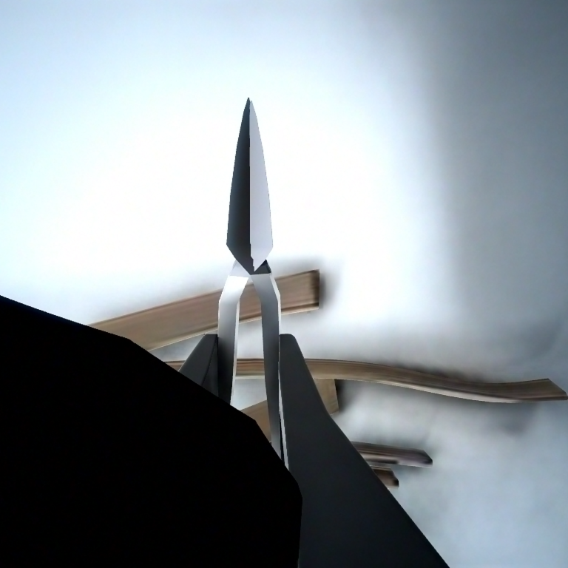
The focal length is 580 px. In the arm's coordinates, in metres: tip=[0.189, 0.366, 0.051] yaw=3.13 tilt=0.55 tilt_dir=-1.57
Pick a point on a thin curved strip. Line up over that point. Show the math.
Thin curved strip: at (345, 371)
Spot straight below the gripper: (267, 283)
Gap right in the image ≈ 0.031 m
Gap up in the image ≈ -0.036 m
Image right, in the arm's axes = (cos(yaw), sin(yaw)) = (cos(3.13), sin(3.13)) = (-1.000, 0.012)
Image up, in the arm's axes = (-sin(yaw), cos(yaw)) = (-0.012, -1.000)
Move = gap right × image right + gap up × image up = 0.031 × (-1.000, 0.012) + (-0.036) × (-0.012, -1.000) = (-0.031, 0.036) m
New position = tip + move = (0.189, 0.366) + (-0.031, 0.036) = (0.158, 0.402) m
Length of the move = √((-0.031)² + 0.036²) = 0.048 m
Lined up before moving (within 0.02 m)? 0.048 ≥ 0.02, so no
